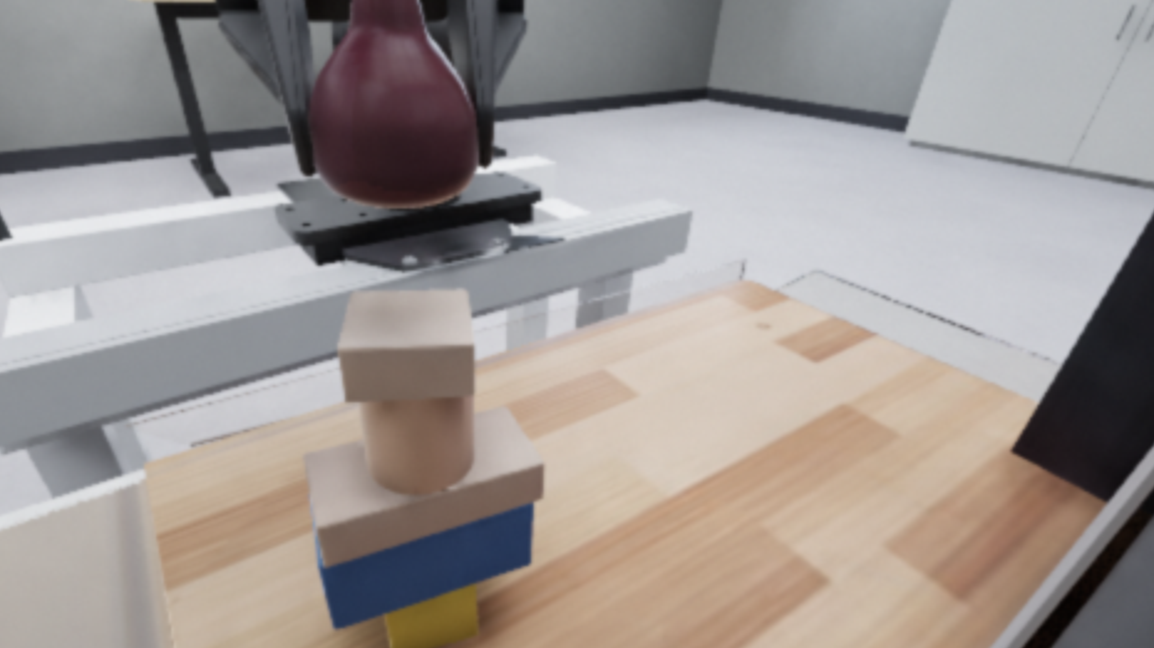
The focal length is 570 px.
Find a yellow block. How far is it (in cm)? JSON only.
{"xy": [433, 616], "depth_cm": 17.0}
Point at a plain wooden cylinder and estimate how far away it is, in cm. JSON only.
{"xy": [438, 453], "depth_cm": 13.5}
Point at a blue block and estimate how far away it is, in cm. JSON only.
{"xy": [438, 554], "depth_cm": 15.3}
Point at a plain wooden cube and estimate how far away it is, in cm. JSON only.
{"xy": [410, 331], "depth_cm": 12.3}
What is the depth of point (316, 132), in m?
0.10
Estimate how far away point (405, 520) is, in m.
0.14
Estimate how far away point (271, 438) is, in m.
0.26
